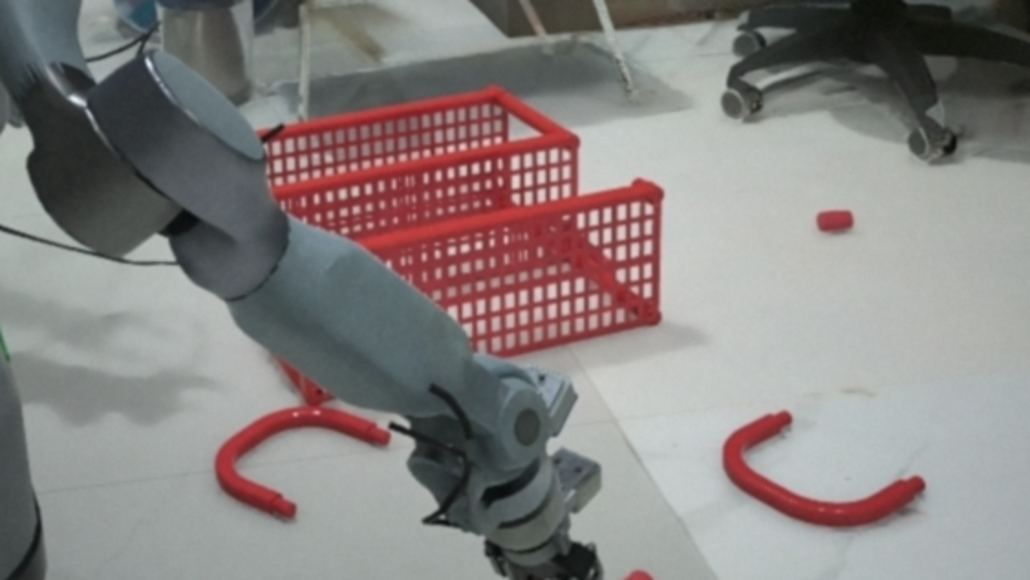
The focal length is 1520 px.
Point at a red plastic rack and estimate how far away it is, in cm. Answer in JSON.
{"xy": [518, 220], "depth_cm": 170.3}
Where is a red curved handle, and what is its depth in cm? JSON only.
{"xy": [278, 418], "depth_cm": 162.4}
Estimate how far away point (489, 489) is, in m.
1.13
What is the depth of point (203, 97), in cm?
91.1
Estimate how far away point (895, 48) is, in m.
2.36
